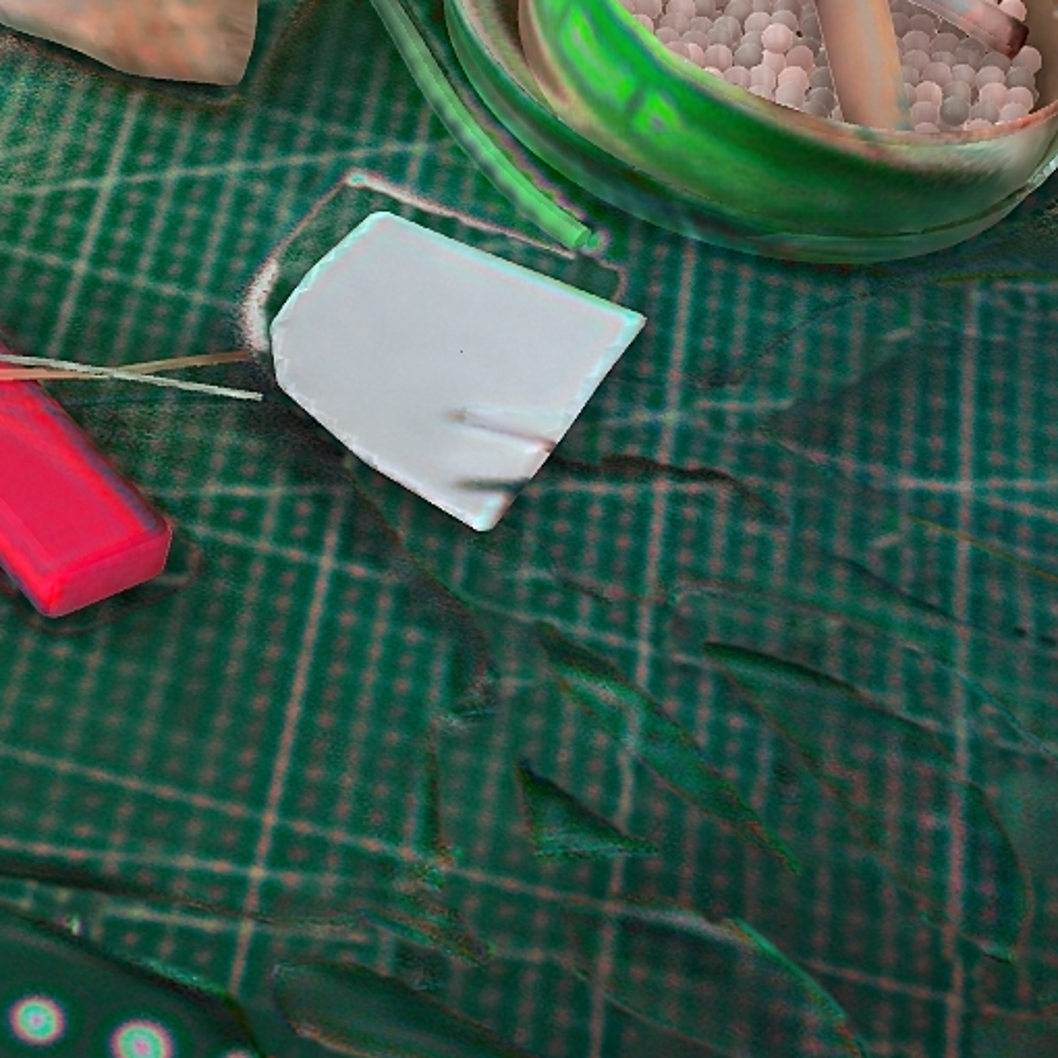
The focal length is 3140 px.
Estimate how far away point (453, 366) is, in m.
0.514
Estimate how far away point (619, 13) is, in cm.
53.4
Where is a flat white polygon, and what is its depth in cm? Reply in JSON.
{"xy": [436, 322], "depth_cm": 52.1}
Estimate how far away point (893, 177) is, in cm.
53.5
